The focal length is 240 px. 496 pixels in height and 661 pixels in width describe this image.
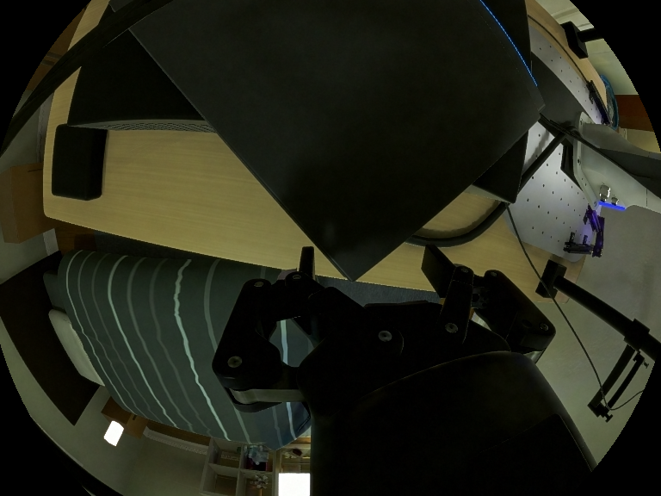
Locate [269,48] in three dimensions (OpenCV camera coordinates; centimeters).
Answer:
(-3.6, -12.0, 10.4)

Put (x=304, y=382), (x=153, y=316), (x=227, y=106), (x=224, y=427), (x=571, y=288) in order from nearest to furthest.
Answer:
(x=304, y=382)
(x=227, y=106)
(x=571, y=288)
(x=153, y=316)
(x=224, y=427)

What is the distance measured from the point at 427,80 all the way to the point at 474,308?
0.148m

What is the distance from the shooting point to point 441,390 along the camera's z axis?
0.116 feet

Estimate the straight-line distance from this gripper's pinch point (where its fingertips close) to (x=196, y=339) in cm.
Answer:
106.3

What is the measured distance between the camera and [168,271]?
2.969 ft

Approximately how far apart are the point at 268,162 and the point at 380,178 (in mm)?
67

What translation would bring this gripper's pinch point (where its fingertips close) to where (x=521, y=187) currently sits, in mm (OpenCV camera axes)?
(249, -91, 85)

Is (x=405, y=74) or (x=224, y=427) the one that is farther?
(x=224, y=427)

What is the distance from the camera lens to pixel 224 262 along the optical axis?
3.231 feet

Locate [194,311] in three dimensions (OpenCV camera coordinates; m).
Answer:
(-0.576, 0.267, 0.863)

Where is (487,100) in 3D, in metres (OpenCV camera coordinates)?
(0.116, -0.109, 0.124)

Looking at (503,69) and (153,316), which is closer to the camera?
(503,69)

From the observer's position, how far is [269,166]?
0.422ft

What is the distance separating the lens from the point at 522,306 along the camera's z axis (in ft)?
0.277

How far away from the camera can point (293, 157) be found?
0.421 feet

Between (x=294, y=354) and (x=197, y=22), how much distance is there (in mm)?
1164

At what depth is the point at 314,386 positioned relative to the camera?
6.3 cm

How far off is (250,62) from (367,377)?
16.7cm

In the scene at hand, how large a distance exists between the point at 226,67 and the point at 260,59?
0.021m

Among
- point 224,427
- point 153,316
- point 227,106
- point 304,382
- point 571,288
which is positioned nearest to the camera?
point 304,382

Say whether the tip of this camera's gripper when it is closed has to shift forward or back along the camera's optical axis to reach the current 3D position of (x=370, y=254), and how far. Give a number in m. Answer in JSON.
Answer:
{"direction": "back", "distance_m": 0.020}

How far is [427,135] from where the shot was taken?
5.15 inches

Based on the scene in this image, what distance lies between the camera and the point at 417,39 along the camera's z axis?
10.8 centimetres

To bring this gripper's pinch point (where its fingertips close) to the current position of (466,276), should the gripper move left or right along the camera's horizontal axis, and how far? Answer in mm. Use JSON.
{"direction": "right", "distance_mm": 45}

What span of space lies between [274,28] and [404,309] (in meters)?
0.174

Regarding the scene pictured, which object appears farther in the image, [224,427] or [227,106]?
[224,427]
